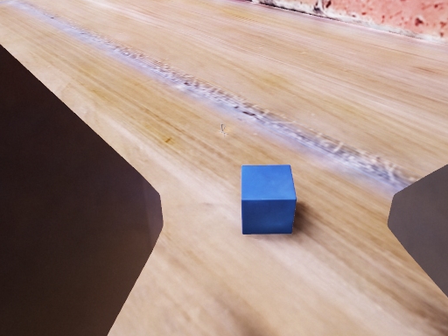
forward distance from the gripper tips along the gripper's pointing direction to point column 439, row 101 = 7 inches
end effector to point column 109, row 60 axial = 11 inches
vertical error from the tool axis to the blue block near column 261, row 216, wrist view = Down 1 inch
